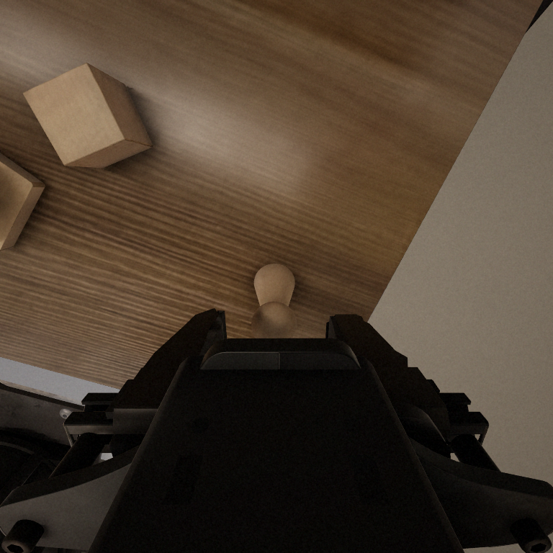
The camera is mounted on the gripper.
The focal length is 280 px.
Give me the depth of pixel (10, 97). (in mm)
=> 136 millimeters.
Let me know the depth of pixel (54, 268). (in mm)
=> 167 millimeters.
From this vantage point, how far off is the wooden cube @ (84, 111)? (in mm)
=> 113 millimeters.
